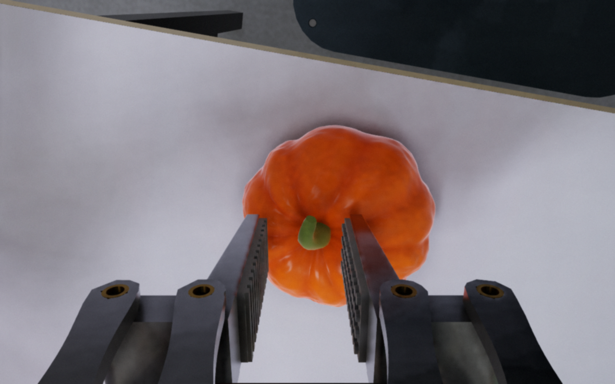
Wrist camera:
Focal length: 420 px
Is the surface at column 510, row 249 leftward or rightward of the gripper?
Right
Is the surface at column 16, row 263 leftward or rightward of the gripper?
Left
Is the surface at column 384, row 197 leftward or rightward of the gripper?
Right
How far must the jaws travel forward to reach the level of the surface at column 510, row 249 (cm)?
4.9 centimeters
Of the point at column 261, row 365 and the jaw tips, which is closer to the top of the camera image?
The jaw tips
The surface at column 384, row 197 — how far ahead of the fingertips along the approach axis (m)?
0.009 meters
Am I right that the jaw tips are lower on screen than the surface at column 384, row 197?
Yes
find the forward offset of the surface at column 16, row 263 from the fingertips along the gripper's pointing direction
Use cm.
9.0 centimeters
